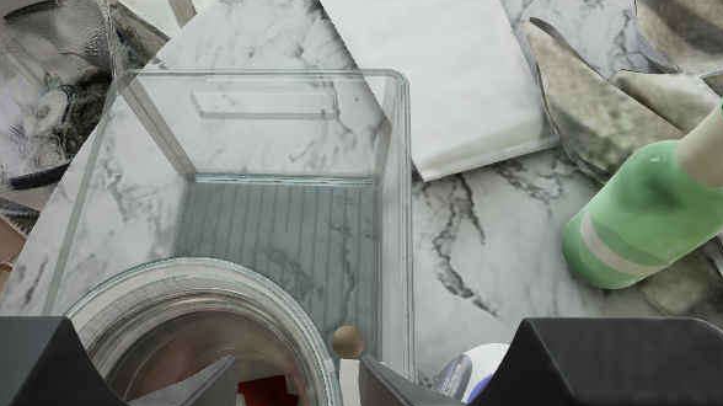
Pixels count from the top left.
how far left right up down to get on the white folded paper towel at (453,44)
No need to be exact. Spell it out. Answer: twelve centimetres right and two centimetres up
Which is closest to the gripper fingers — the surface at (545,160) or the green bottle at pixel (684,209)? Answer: the green bottle at pixel (684,209)
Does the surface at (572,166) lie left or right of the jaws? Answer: right
